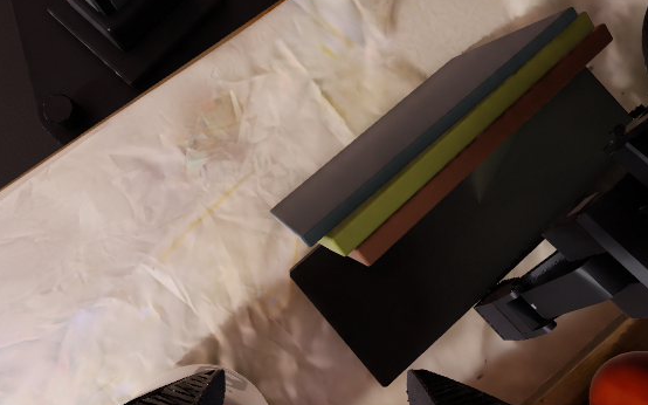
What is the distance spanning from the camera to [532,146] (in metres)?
0.322

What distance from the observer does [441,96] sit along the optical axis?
0.927ft

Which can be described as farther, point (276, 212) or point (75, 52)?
point (75, 52)

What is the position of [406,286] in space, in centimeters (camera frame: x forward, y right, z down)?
(30.4, 5.7, 5.8)

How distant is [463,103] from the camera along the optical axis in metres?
0.242

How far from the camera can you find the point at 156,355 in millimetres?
332

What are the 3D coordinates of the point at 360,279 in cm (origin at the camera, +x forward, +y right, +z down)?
(30.1, 2.5, 5.2)

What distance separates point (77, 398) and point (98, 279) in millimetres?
88

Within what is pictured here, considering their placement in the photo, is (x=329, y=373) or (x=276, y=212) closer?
(x=276, y=212)

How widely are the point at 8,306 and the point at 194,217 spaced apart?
14.9 centimetres

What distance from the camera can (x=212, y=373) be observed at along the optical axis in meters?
0.145

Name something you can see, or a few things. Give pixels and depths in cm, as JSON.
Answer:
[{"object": "green book", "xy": [346, 235], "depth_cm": 22.1}]

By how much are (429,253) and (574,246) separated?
0.364ft

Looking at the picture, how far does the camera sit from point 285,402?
13.38 inches

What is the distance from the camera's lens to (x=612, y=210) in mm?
186

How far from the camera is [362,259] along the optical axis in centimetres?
22.6

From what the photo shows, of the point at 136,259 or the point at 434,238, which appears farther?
the point at 136,259

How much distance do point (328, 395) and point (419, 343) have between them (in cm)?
9.3
